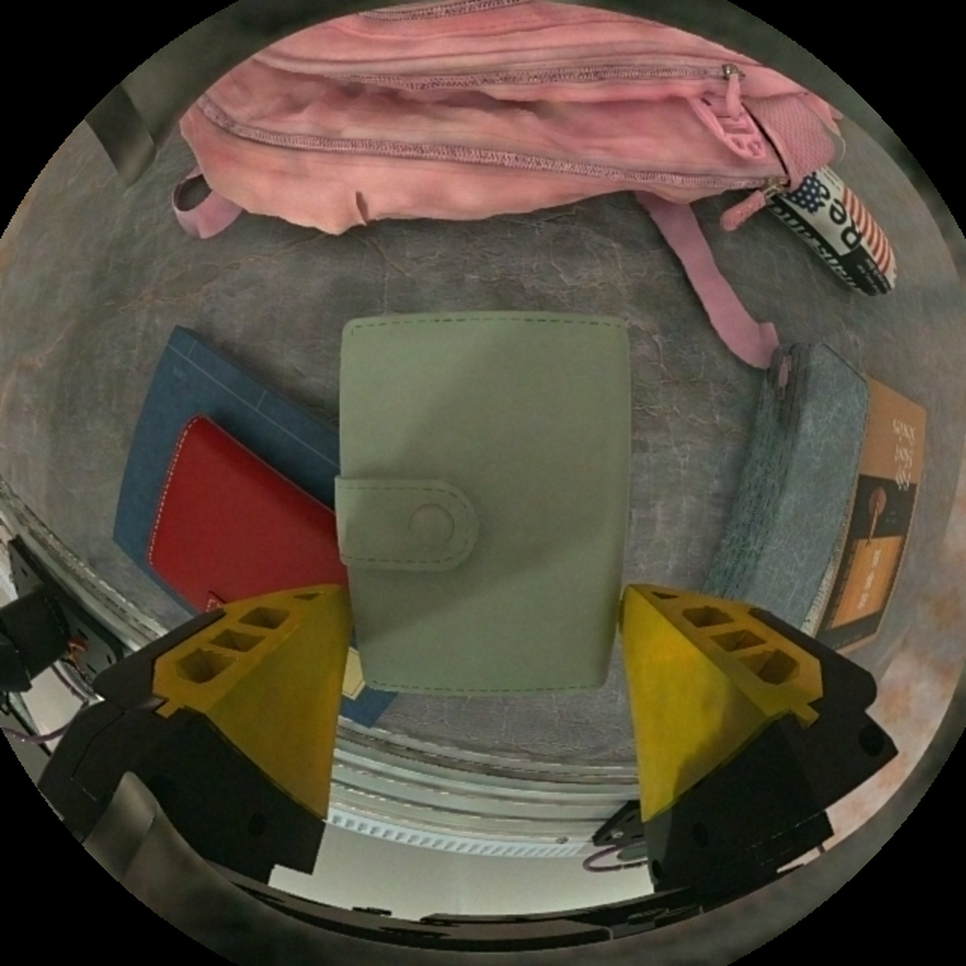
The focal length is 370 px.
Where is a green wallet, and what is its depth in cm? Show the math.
Position in the image: (465, 470)
Edge pixels: (335, 503), (629, 503)
Span in the image = 629 - 335 = 294 px
Physical span: about 7.3 cm
Depth = focal length * physical span / span in the image = 370 * 7.3 / 294 = 9.2 cm
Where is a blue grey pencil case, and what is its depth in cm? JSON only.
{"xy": [761, 547], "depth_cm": 13.3}
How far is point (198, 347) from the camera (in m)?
0.123
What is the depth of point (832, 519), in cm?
12.8
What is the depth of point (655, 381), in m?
0.149
